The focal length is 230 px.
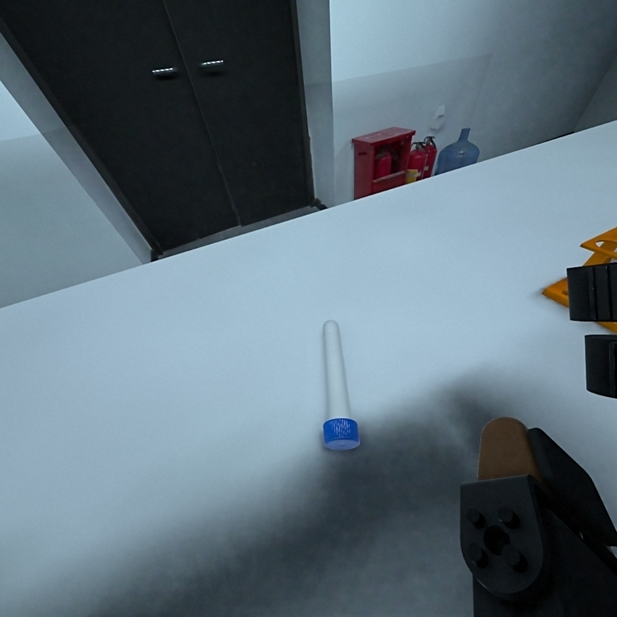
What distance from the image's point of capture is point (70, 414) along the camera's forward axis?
182 millimetres

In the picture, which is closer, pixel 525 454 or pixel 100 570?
pixel 525 454

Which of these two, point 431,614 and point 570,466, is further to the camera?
point 431,614

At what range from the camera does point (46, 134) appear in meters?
1.052

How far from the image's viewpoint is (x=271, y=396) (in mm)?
174

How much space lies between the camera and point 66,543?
0.128 m

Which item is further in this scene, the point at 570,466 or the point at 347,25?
the point at 347,25

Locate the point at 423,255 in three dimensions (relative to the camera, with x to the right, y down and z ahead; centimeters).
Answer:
(13.9, -6.4, 27.3)

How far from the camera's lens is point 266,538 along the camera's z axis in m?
0.120

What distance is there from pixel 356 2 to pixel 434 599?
2.076 metres

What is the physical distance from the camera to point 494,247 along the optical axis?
0.268 m

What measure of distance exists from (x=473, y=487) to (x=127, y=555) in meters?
0.175

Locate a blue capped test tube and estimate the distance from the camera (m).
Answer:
[335, 357], 0.172 m

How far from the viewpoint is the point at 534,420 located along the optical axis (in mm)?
143

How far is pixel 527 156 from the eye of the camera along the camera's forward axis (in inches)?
18.27

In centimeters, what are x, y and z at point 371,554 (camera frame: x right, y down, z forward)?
(3.1, 12.1, 11.2)

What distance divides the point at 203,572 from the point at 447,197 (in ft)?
1.631

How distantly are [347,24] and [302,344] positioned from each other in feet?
6.247
